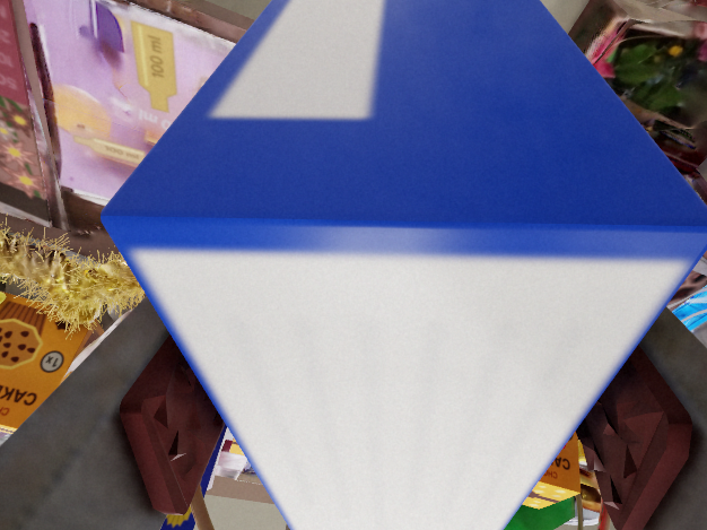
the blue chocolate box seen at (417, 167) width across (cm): 5
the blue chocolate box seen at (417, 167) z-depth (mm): 33
